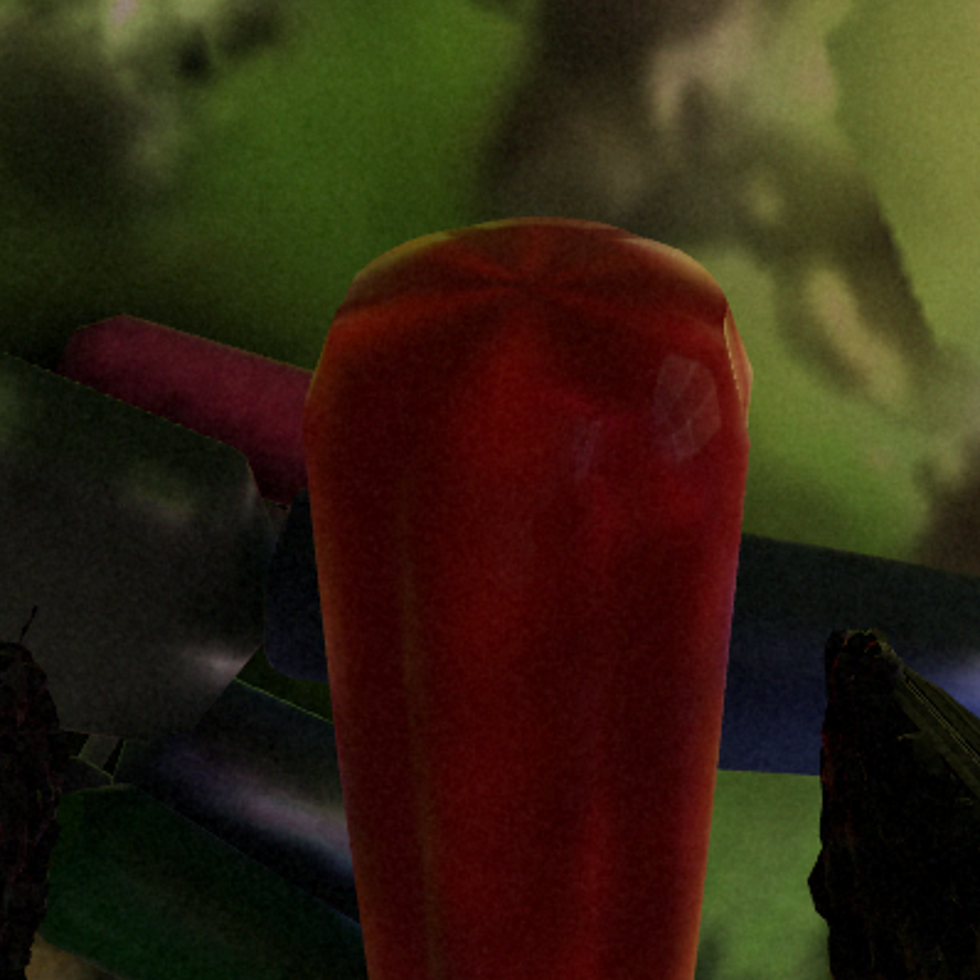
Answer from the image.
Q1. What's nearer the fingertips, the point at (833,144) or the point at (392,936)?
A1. The point at (392,936).

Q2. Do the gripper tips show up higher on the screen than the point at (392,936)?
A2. Yes.

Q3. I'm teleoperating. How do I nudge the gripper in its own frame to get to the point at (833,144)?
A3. 4.0 cm right, 1.7 cm up, 6.5 cm forward.

